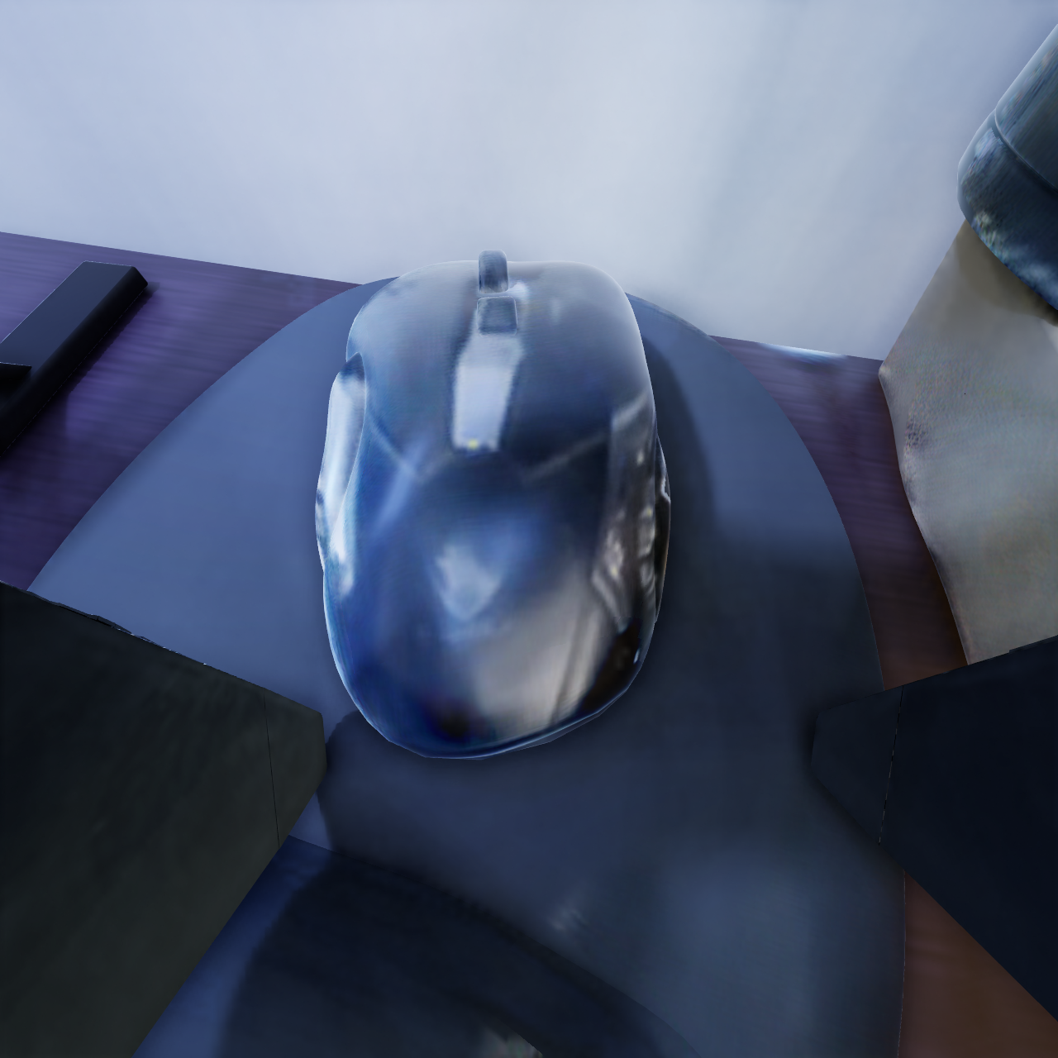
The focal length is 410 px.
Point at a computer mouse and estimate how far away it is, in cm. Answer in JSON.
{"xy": [453, 431], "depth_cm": 6.2}
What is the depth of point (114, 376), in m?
0.12
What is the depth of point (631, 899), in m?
0.07
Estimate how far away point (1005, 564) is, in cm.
8.0
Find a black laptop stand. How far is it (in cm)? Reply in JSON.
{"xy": [30, 349], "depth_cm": 11.1}
